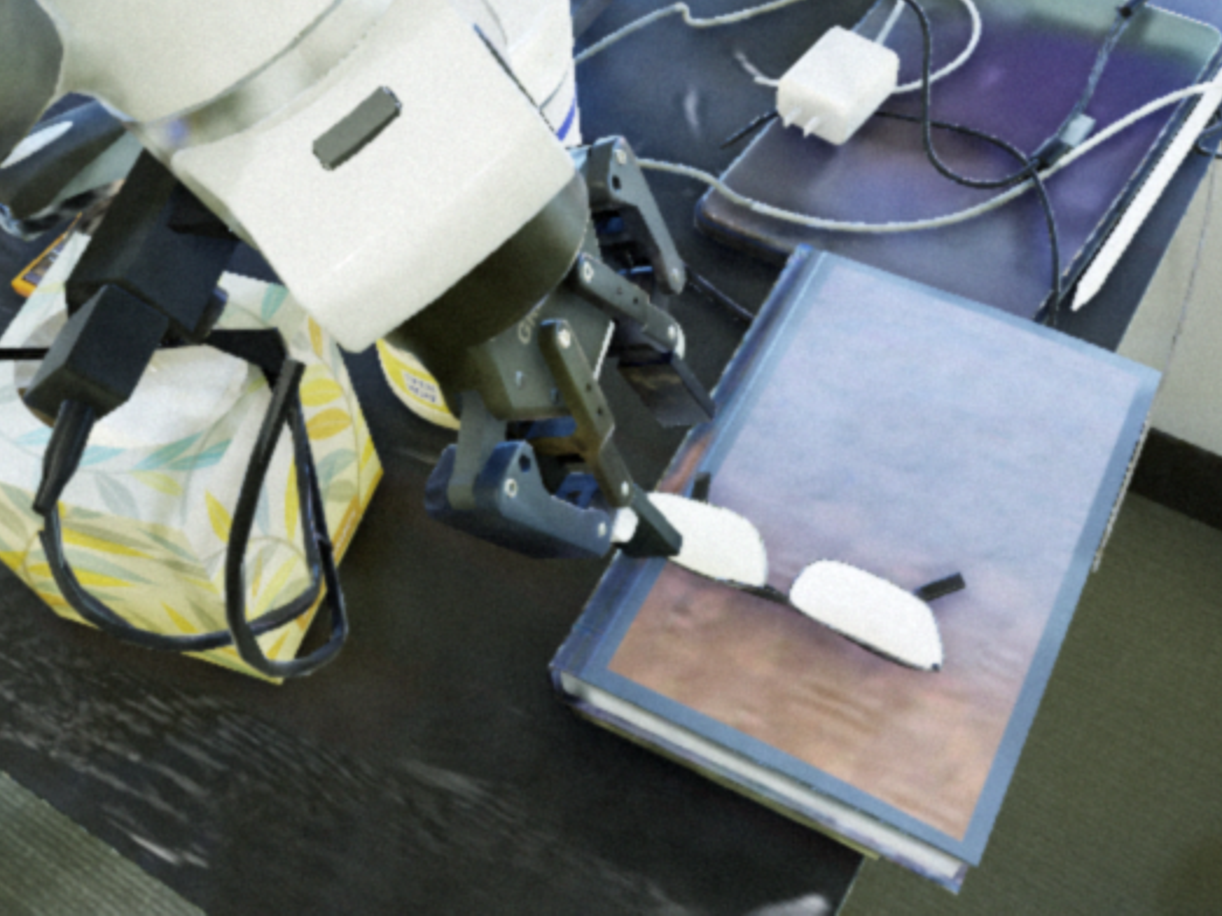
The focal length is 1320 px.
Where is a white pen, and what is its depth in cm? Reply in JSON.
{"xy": [1104, 258], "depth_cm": 65.3}
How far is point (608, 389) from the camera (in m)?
0.639
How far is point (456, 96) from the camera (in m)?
0.271
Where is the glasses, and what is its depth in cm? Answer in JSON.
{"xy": [879, 611], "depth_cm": 49.2}
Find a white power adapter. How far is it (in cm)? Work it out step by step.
Position in the image: (856, 85)
Edge pixels: (798, 125), (876, 43)
Apparent size = √((876 − 798)² + (125 − 43)²) = 113 px
Physical size ≈ 5.8 cm
Depth = focal length × physical size / apparent size = 1320 × 5.8 / 113 = 67.8 cm
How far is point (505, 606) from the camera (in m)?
0.578
